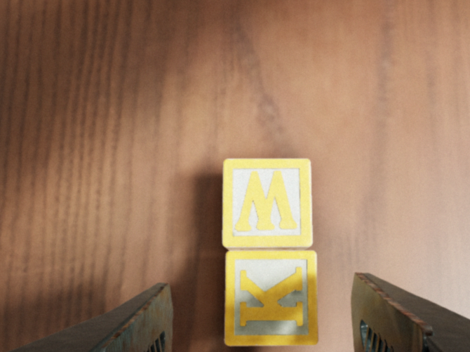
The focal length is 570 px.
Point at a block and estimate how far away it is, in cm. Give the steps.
Pixel: (267, 298)
Edge pixels: (271, 250), (271, 345)
Apparent size = 345 - 250 = 95 px
True size ≈ 2.9 cm
Distance = focal length * true size / apparent size = 570 * 2.9 / 95 = 17.4 cm
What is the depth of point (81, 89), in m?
0.23
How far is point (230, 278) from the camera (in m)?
0.18
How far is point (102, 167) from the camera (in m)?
0.22
